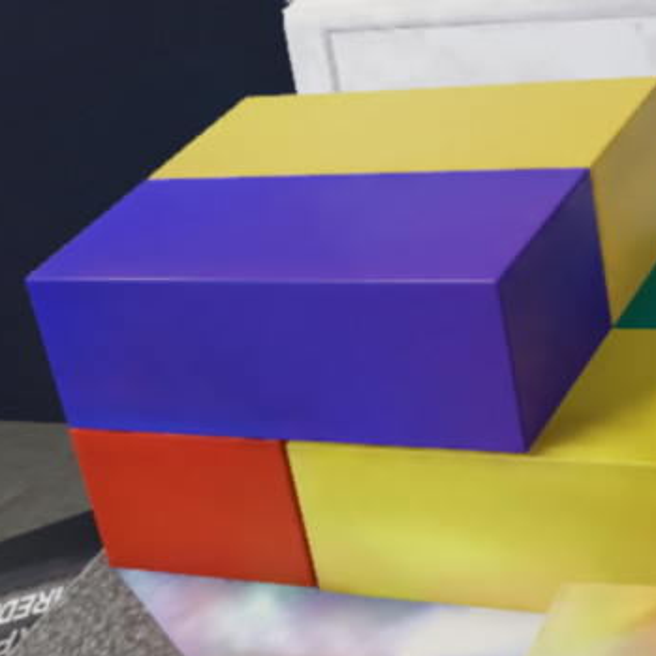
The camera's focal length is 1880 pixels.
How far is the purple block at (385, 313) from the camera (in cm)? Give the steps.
Physical size ≈ 21.1 cm
Opposite edges: (37, 323), (608, 308)
Size in pixels = √((608 - 37)² + (323 - 308)²) = 571 px
Distance from the camera = focal length × physical size / size in pixels = 1880 × 21.1 / 571 = 69.5 cm
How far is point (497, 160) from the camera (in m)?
0.700
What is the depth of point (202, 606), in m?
0.726
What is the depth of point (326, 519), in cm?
69.5
